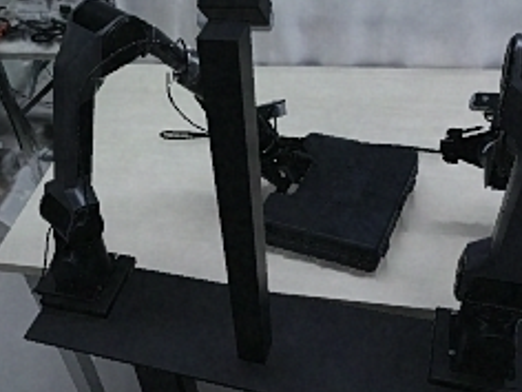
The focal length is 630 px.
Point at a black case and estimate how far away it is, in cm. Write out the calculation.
Position in the image: (339, 204)
Edge pixels: (281, 182), (400, 214)
Size in pixels = √((400 − 281)² + (214 − 182)²) = 123 px
Real size ≈ 21.6 cm
Distance from the camera = focal length × real size / size in pixels = 630 × 21.6 / 123 = 110.6 cm
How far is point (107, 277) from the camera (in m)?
1.027
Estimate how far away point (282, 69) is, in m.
1.512
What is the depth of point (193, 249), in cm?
111.0
